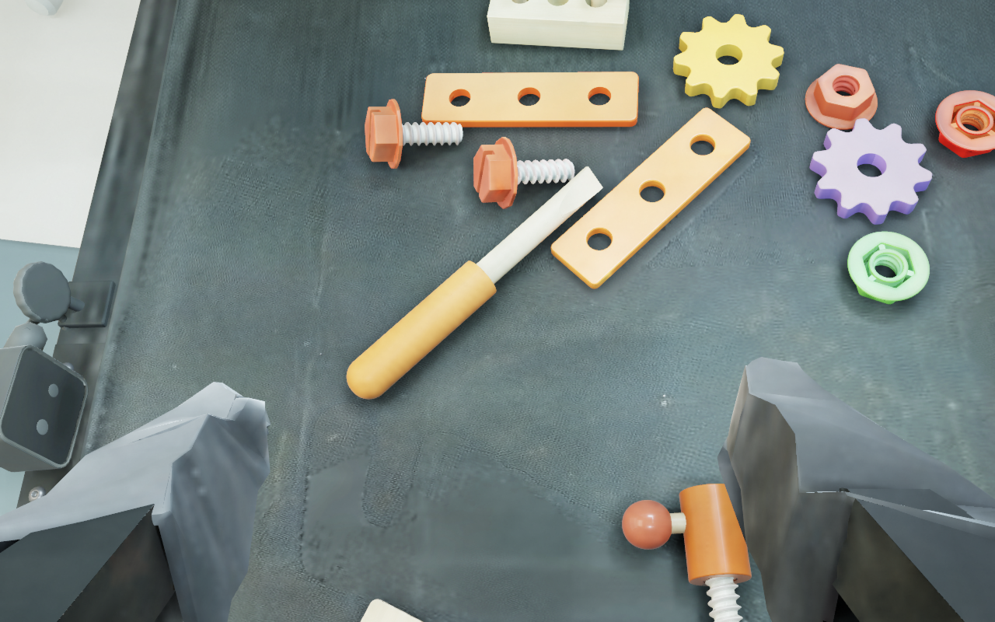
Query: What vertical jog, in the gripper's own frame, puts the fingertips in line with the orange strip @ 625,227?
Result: The up/down move of the end effector in its own frame that lines it up with the orange strip @ 625,227 is 12.4 cm down.
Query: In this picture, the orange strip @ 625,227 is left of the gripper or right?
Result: Right, judging by the image.
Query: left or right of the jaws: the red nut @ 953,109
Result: Right, judging by the image.
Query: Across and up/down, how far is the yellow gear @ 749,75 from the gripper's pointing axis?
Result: Aligning the claw with the yellow gear @ 749,75 in gripper coordinates takes 12.6 cm right and 6.8 cm down.
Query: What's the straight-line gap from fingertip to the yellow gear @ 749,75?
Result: Roughly 41.7 cm.
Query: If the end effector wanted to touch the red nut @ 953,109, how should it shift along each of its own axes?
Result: Shift 21.6 cm right, 7.5 cm down and 35.9 cm forward.
